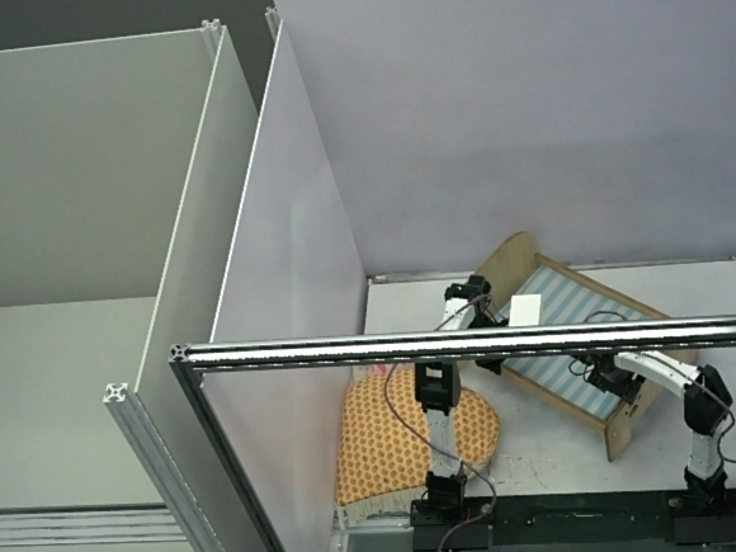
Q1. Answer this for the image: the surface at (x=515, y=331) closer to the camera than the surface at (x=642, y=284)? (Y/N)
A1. Y

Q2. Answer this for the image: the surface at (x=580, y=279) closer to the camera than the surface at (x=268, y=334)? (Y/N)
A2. N

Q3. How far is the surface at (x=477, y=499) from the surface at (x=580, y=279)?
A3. Best guess: 2.2 ft.

